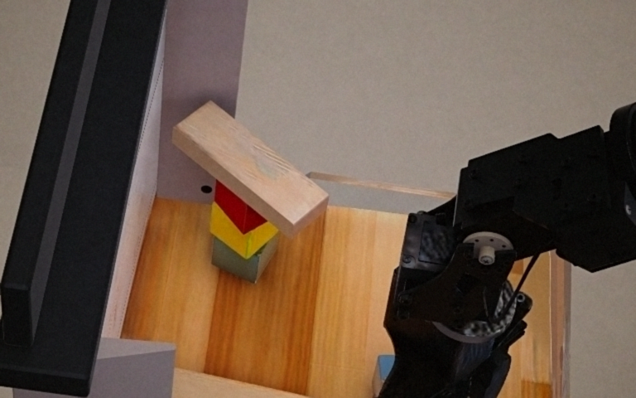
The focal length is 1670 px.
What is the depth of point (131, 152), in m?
0.564
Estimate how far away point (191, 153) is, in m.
0.912
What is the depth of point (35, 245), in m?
0.497
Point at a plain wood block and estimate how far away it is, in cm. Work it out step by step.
Position in the image: (209, 133)
Opposite edges: (187, 116), (313, 220)
Span in the image = sqrt((313 - 187)^2 + (220 - 116)^2) = 163 px
True span: about 9.2 cm
Distance from the camera = focal length * true span / span in the image = 1670 * 9.2 / 163 = 94.3 cm
